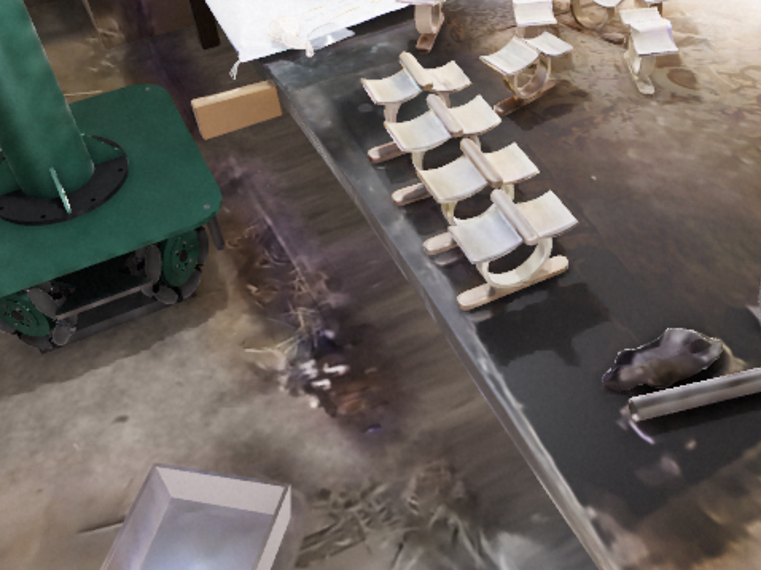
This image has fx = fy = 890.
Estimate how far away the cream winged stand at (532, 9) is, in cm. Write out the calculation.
True span ~ 5.3 cm
Edge pixels: (514, 13), (552, 5)
Span in pixels = sqrt((552 - 514)**2 + (13 - 5)**2) = 39 px
Distance from the camera = focal length * true span / span in pixels = 890 * 5.3 / 39 = 120.9 cm
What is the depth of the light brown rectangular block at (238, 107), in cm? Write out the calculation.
True span ~ 11.9 cm
Edge pixels: (195, 120), (278, 97)
Span in pixels = sqrt((278 - 195)**2 + (120 - 97)**2) = 86 px
Distance from the camera = focal length * true span / span in pixels = 890 * 11.9 / 86 = 123.2 cm
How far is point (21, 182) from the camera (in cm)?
157.1
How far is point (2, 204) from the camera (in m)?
1.579
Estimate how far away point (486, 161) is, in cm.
92.9
